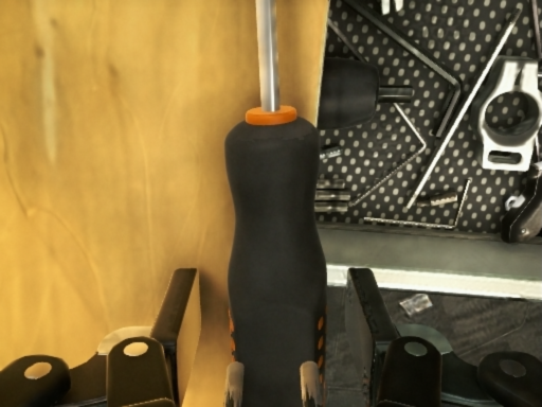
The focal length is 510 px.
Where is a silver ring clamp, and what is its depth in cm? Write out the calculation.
Pixel: (517, 140)
Opposite edges: (503, 169), (509, 56)
Size in pixels = sqrt((509 - 503)^2 + (169 - 56)^2) = 113 px
Actual size ≈ 5.3 cm
Depth = focal length * actual size / size in pixels = 510 * 5.3 / 113 = 23.9 cm
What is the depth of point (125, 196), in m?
0.147
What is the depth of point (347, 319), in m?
0.154
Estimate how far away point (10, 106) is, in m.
0.139
